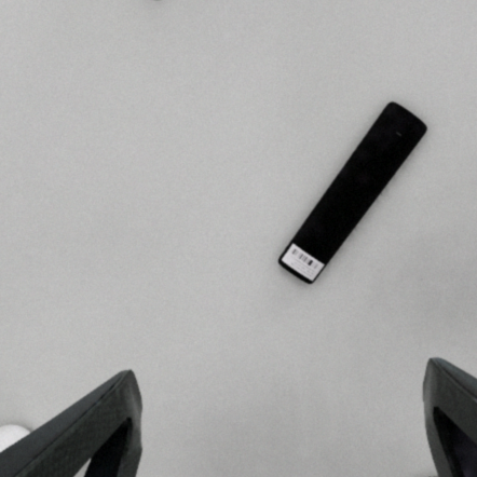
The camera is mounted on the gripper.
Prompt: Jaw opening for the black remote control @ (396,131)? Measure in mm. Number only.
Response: 35

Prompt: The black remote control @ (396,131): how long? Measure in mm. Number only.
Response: 147

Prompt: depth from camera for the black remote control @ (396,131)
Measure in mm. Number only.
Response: 251

